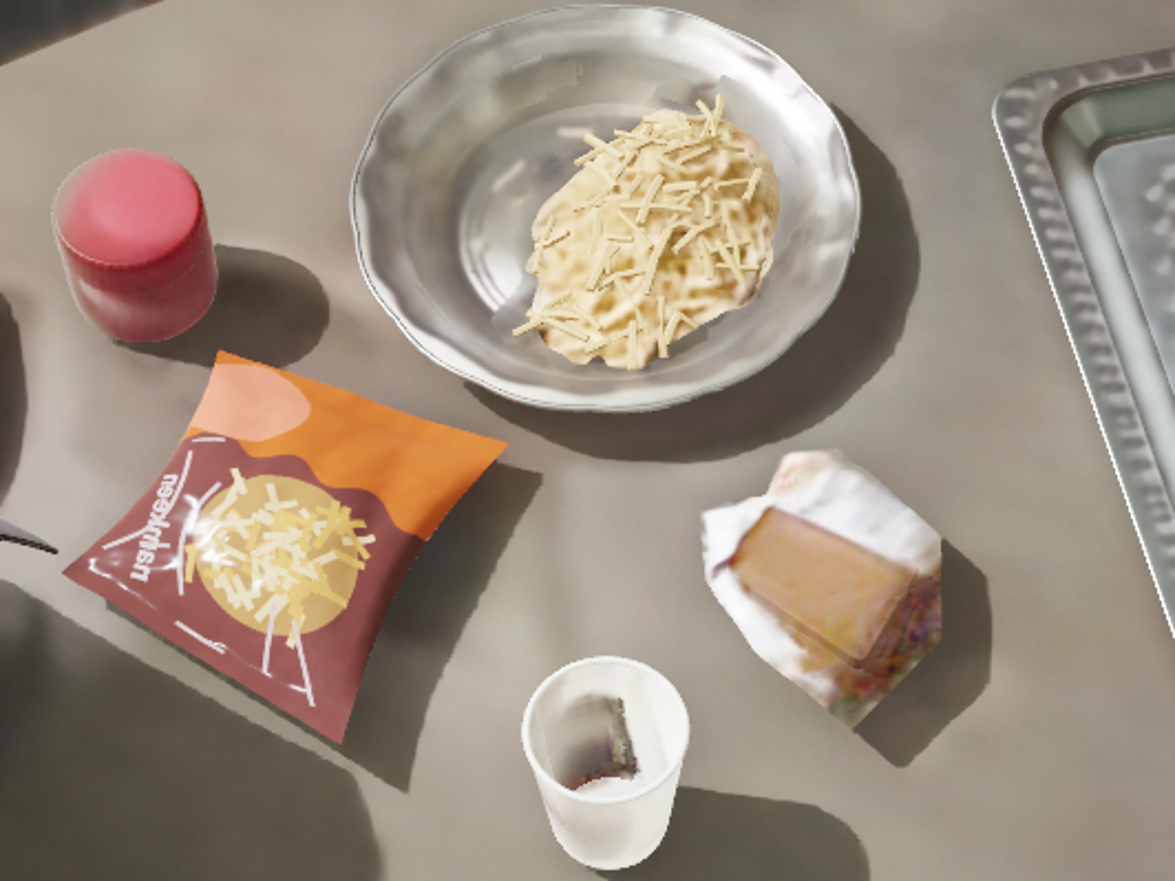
Of the white cup and the steel snack plate at pixel 599,73, the one with the larger depth is the steel snack plate.
To fit around the white cup, the fingers should spread 5 cm.
